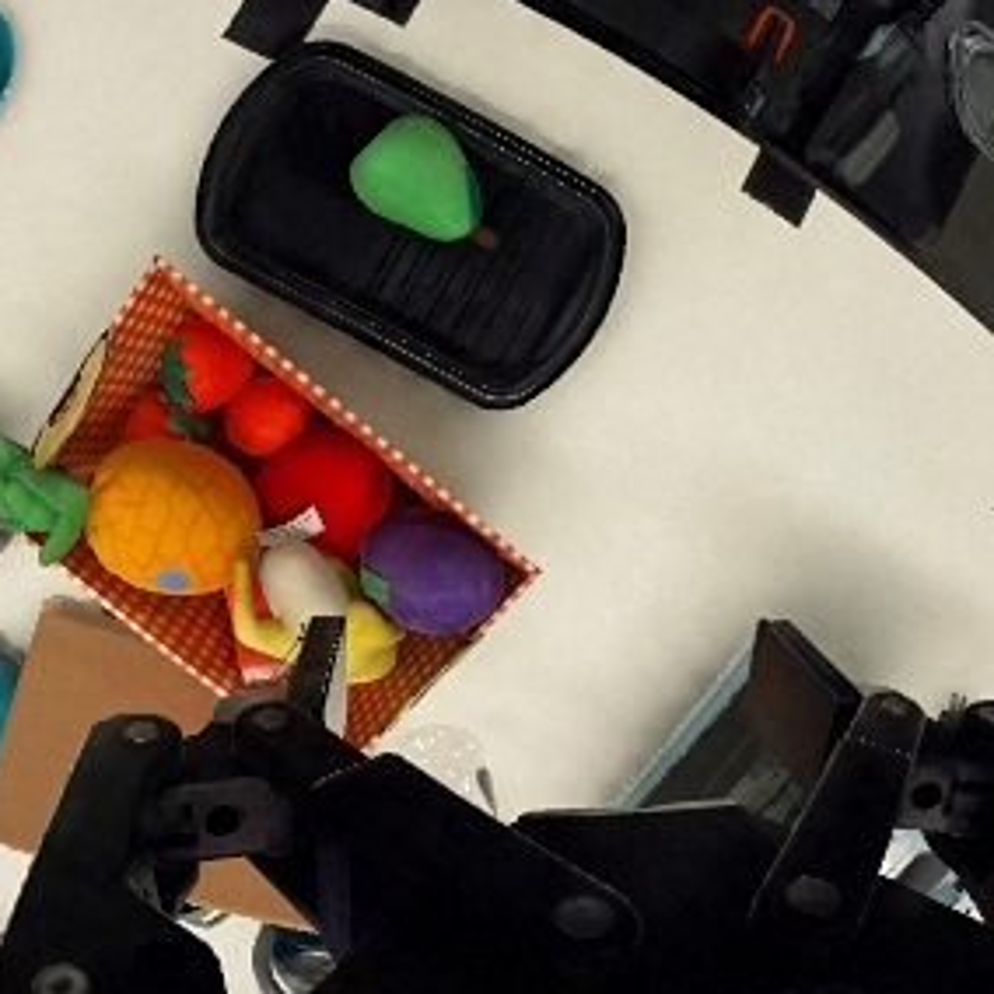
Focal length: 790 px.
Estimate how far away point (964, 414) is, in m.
0.52
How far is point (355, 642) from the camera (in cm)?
43.4
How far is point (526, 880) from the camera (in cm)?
7.4
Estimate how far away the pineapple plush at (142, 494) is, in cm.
42.5
